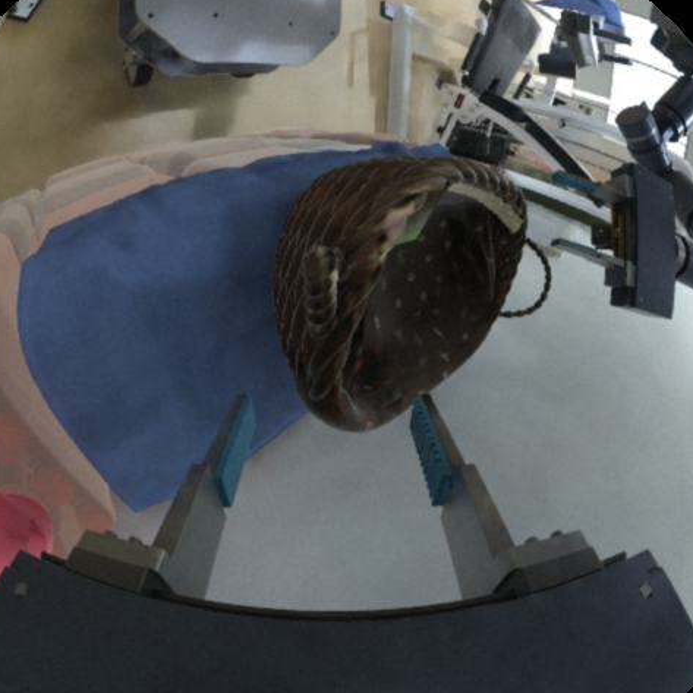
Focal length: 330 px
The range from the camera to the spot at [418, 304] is 38.8cm.
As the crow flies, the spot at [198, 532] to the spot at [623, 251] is 41.3cm.
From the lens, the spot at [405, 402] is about 28.6cm away.
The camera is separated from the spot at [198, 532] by 7.6cm.
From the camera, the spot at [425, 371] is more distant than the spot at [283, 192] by 10.3cm.
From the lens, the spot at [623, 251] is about 25.8cm away.
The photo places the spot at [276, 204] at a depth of 21.8cm.
